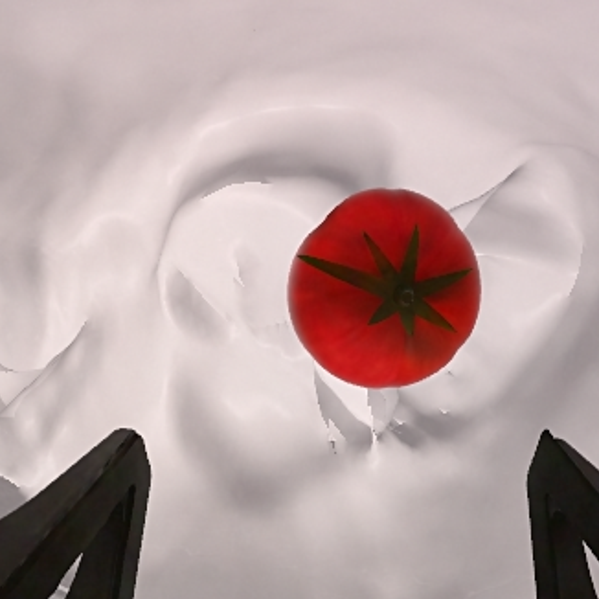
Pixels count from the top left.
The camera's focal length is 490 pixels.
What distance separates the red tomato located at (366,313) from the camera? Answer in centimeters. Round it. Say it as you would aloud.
seventeen centimetres
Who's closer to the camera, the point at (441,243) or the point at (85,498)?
the point at (85,498)
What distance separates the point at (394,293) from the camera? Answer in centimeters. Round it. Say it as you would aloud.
seventeen centimetres
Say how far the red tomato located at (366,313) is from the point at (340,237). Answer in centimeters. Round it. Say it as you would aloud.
three centimetres
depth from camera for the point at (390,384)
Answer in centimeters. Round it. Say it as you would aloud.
eighteen centimetres
